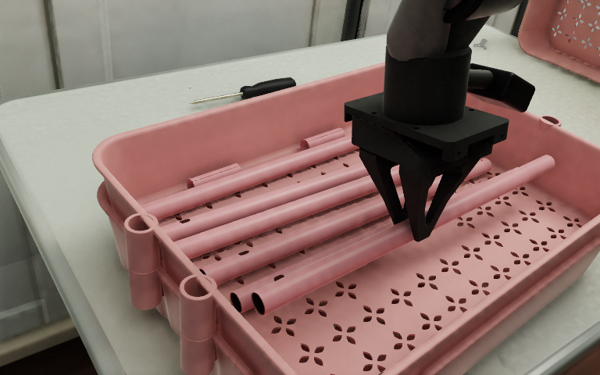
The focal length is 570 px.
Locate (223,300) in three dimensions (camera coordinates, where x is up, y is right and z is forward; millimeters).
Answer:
(-66, -45, 332)

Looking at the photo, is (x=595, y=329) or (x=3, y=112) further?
(x=3, y=112)

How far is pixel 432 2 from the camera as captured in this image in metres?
0.33

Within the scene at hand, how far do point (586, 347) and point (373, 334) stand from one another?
20.1 cm

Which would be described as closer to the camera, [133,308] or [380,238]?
[380,238]

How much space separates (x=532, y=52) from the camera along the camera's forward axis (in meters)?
1.03

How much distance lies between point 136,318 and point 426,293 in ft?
0.76

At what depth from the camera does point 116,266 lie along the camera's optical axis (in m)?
0.49

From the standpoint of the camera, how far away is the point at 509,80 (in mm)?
424

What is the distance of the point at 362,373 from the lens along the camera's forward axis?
38.3 centimetres

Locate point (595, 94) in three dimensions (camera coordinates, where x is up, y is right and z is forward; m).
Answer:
(0.148, 0.473, 0.914)

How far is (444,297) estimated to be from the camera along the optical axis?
45.0 cm

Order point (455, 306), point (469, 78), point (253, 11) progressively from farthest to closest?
point (253, 11), point (455, 306), point (469, 78)

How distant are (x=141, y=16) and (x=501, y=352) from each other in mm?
711

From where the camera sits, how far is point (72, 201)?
0.56 meters

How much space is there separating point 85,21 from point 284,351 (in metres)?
0.64

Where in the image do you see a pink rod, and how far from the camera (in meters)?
(304, 241), 0.467 meters

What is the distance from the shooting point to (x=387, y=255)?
483 mm
